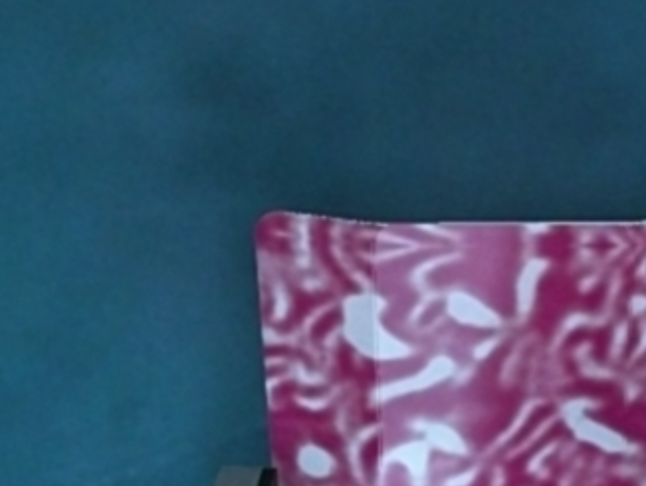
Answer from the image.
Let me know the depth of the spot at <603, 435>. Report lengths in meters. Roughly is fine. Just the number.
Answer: 0.15
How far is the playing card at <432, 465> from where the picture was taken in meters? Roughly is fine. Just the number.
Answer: 0.15
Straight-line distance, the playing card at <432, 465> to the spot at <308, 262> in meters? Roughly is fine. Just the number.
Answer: 0.03
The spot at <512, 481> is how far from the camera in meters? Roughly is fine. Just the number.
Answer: 0.15
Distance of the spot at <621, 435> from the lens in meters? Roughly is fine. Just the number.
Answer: 0.15
